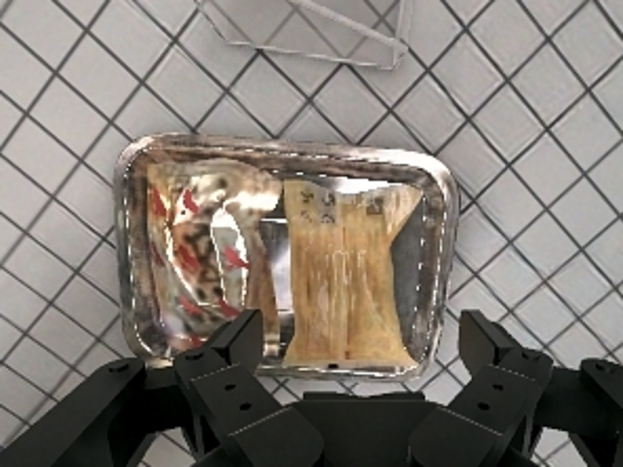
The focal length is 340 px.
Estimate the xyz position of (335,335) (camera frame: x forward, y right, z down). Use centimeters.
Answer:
(24.7, 2.2, 7.9)

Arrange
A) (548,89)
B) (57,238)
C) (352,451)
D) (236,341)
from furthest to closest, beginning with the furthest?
(57,238)
(548,89)
(236,341)
(352,451)

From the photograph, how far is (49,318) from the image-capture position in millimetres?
318

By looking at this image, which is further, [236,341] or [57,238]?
[57,238]

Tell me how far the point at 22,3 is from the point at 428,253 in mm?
338

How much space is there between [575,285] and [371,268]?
18.0 centimetres

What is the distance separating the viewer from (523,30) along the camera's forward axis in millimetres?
236

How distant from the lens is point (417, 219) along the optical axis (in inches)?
10.16

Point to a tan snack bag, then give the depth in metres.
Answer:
[344,331], 0.246 metres

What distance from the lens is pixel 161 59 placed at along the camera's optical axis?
0.276 metres

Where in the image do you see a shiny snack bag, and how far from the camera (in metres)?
(201,234), 0.259 metres

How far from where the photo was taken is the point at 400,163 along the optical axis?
0.242 m

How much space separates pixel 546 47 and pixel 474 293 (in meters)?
0.191

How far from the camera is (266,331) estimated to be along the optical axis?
276 millimetres

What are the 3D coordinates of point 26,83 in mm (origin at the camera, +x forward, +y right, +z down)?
(292, -199, -105)

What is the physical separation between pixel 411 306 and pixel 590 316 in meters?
0.158

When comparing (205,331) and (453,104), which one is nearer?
(453,104)

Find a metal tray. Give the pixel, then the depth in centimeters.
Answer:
(415, 240), 26.0 centimeters

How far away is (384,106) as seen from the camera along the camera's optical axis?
256 mm

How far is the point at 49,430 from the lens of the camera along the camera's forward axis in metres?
0.076
